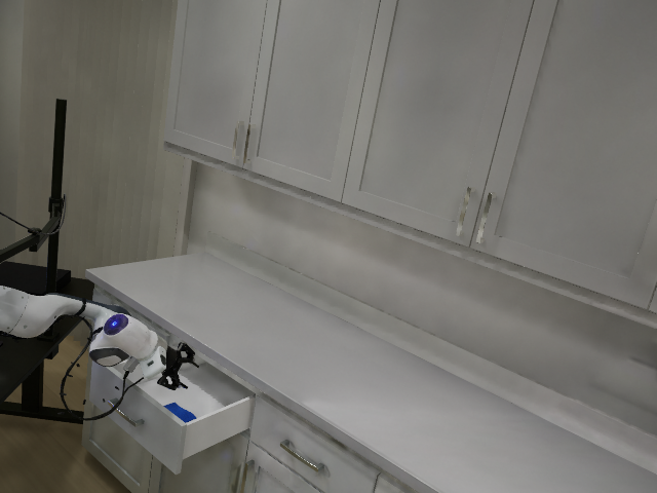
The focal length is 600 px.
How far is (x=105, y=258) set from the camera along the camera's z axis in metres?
3.348

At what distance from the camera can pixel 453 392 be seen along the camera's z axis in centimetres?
201.5

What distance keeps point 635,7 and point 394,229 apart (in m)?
0.868

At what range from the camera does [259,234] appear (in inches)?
107.11

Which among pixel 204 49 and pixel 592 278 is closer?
pixel 592 278

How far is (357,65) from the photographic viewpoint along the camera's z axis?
187.7cm

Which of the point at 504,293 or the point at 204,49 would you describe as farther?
the point at 204,49

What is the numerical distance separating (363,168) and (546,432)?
101.4cm

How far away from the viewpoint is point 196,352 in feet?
6.916

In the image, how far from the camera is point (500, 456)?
1702 millimetres

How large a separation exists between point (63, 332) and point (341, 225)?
1.153 m

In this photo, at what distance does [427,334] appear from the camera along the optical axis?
219.7 cm

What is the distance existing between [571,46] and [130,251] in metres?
2.426

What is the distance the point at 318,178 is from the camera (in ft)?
6.645

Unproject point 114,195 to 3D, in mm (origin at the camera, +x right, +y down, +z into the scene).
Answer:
(-1170, -278, 3254)

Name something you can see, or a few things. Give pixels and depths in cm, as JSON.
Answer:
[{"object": "drawer", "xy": [312, 460], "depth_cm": 178.4}]

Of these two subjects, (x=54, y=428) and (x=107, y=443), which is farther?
(x=54, y=428)

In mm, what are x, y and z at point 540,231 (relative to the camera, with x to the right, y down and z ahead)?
(564, -40, 1584)
